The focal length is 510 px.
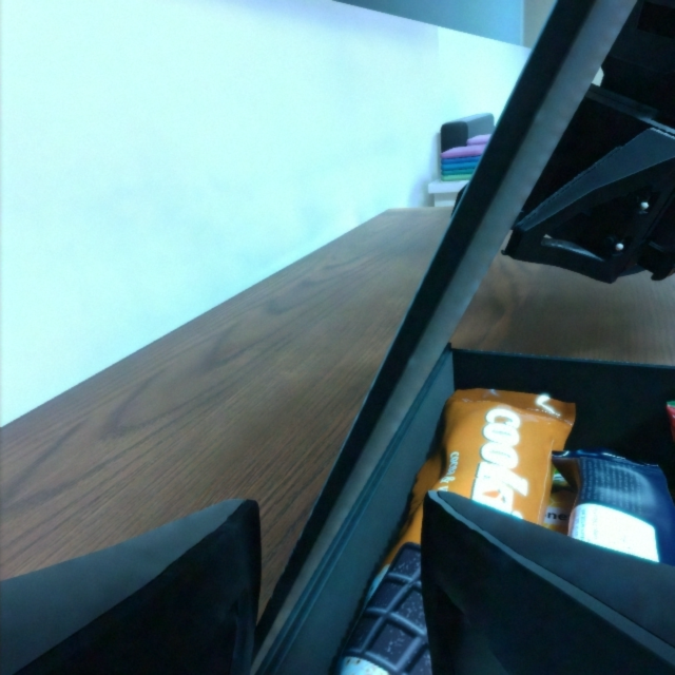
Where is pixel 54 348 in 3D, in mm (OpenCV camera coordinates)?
(-286, 11, 517)

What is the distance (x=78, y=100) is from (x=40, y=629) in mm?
605

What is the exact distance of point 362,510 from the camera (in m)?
0.163

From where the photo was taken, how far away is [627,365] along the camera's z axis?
22.4 cm

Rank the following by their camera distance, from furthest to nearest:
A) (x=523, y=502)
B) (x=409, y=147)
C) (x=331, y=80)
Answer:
1. (x=409, y=147)
2. (x=331, y=80)
3. (x=523, y=502)

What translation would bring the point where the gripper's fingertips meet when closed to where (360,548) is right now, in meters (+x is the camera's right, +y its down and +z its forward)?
(0.007, 0.036, 0.081)

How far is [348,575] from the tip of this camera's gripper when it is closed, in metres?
0.085

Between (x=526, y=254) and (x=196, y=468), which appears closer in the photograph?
(x=526, y=254)

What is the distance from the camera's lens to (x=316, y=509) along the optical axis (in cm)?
5.4

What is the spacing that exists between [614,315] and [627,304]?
32 millimetres

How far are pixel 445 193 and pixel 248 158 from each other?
0.719 m

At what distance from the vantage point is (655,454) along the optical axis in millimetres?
235

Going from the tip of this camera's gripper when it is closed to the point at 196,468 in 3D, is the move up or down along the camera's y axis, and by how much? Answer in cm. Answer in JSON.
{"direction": "down", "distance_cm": 5.4}

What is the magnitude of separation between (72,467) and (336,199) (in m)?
0.772

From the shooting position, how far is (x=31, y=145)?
48.1 centimetres

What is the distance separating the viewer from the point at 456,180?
1.323 m

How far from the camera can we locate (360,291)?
610mm

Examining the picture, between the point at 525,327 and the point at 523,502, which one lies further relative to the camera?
the point at 525,327

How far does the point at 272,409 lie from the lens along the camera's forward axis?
384 mm

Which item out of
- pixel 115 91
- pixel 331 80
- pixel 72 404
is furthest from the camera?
pixel 331 80

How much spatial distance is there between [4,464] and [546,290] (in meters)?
0.506

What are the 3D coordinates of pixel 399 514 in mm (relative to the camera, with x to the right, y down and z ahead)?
(23, 67, 195)

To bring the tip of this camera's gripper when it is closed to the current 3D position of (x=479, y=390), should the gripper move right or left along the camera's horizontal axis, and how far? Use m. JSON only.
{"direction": "right", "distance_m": 0.069}

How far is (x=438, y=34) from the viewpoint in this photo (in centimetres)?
144.6

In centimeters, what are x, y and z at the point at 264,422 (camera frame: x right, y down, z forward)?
(-5.3, 6.1, 37.0)

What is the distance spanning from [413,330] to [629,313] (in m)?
0.490
